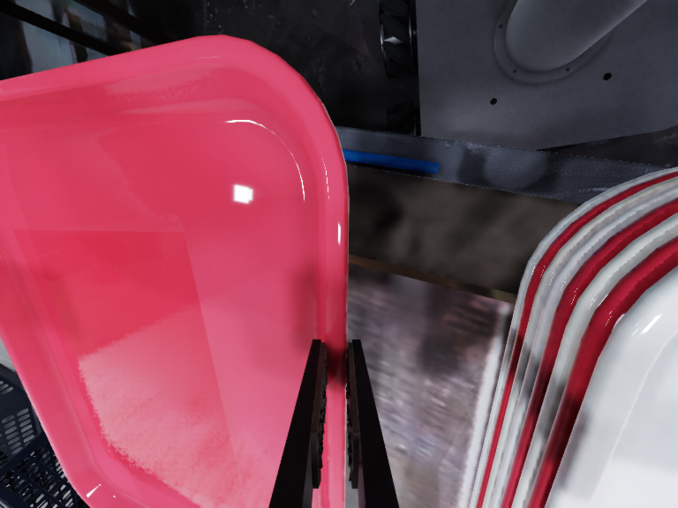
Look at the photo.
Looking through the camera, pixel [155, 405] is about two hundred fourteen millimetres away.
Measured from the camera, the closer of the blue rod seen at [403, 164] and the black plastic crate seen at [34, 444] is the blue rod.
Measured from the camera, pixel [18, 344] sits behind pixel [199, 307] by seventy-five millimetres.
